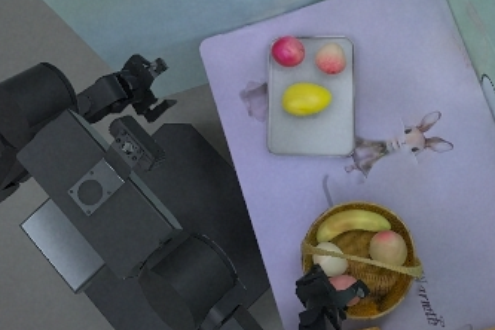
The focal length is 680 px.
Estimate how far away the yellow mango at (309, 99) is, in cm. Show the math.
Actual span ≈ 11.5 cm
Edge pixels: (282, 99), (331, 99)
Span in the image = 331 − 282 = 49 px
Depth = focal length × actual span ÷ span in the image = 680 × 11.5 ÷ 49 = 159.6 cm
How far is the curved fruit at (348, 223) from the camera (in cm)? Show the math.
Actual span ≈ 15.4 cm
Edge pixels: (318, 229), (384, 217)
Span in the image = √((384 − 318)² + (229 − 217)²) = 67 px
Depth = focal length × actual span ÷ span in the image = 680 × 15.4 ÷ 67 = 156.3 cm
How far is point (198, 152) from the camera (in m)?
2.202
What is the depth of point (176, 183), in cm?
218.8
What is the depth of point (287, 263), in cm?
161.0
